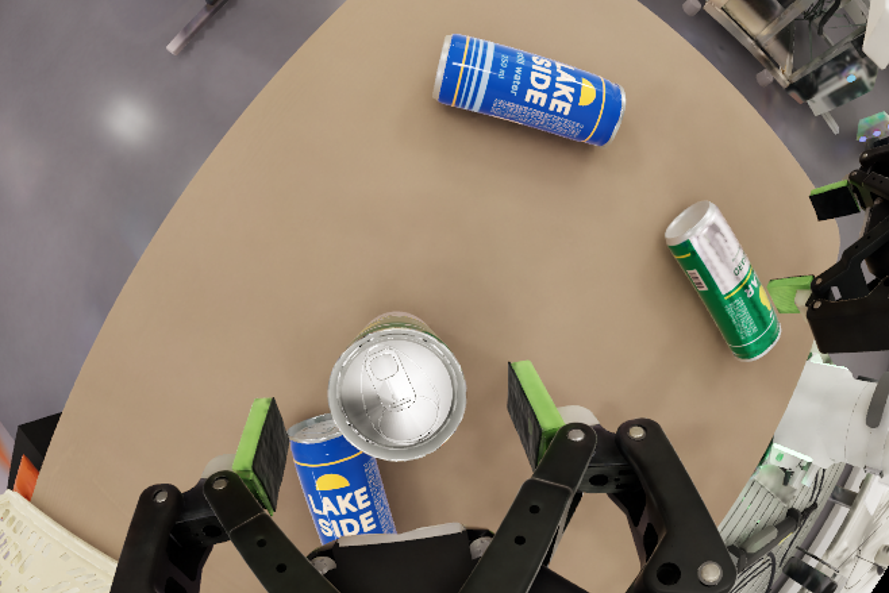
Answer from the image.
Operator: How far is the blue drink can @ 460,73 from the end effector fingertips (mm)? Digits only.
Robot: 198
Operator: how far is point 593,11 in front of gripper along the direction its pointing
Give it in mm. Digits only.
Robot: 216
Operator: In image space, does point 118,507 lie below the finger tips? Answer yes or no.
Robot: Yes.
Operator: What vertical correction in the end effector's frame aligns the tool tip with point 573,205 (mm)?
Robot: up by 44
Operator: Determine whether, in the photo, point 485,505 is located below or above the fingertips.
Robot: Below.
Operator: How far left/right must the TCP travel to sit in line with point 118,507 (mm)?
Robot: left by 249
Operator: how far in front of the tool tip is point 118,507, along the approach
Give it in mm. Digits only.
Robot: 57
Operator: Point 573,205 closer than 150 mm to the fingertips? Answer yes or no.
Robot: No.
